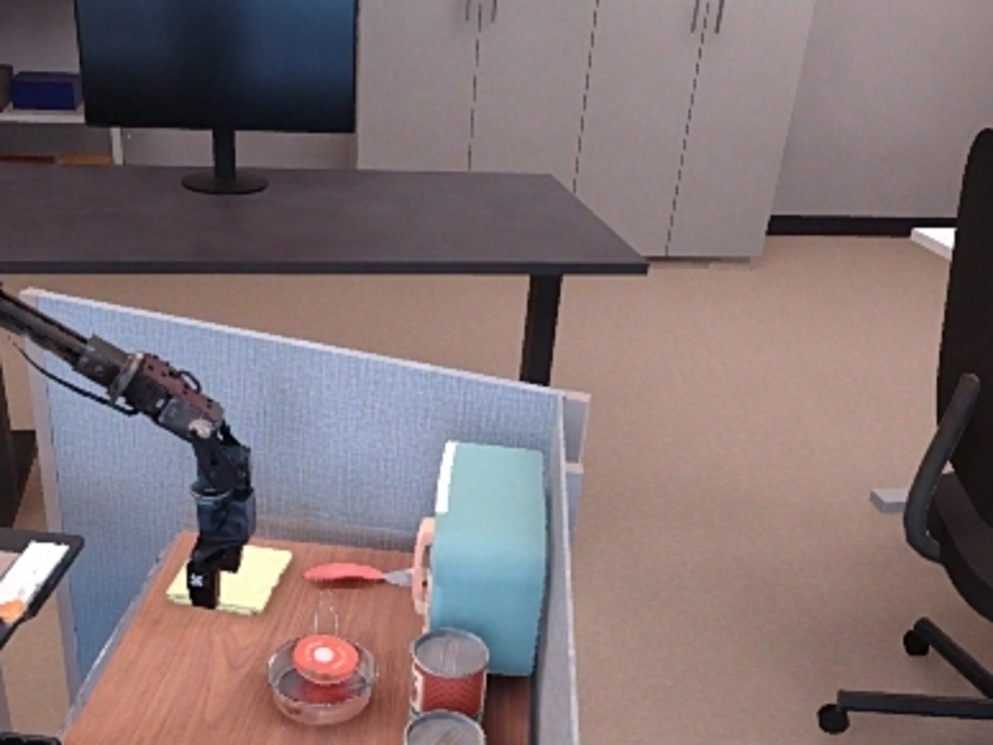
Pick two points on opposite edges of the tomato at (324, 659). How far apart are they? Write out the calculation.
True size ≈ 5.8 cm
Endpoints: (294, 659), (358, 659)
Size in pixels = 358 - 294 = 64 px
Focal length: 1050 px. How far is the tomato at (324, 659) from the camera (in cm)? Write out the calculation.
Distance from the camera = focal length * true size / size in pixels = 1050 * 5.8 / 64 = 95.2 cm
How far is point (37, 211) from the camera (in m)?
2.199
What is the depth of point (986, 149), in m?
1.617
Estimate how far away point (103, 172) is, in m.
2.508
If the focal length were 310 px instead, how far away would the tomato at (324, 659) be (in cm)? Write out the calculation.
Distance from the camera = focal length * true size / size in pixels = 310 * 5.8 / 64 = 28.1 cm
